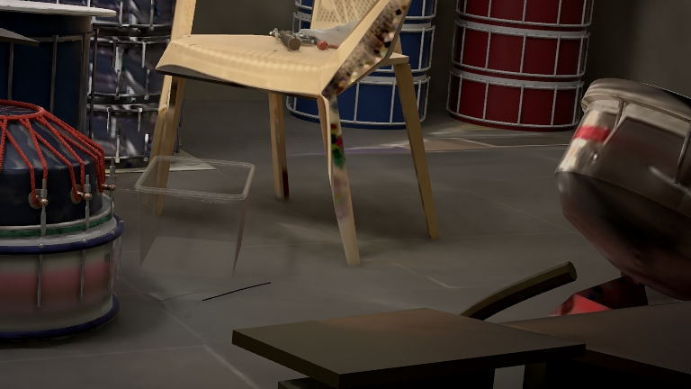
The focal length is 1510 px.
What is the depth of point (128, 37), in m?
3.750
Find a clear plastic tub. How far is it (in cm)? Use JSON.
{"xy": [171, 226], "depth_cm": 284.8}
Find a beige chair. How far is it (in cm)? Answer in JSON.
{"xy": [275, 64], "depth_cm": 312.7}
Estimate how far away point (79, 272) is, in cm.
242.3
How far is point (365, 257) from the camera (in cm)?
313.9
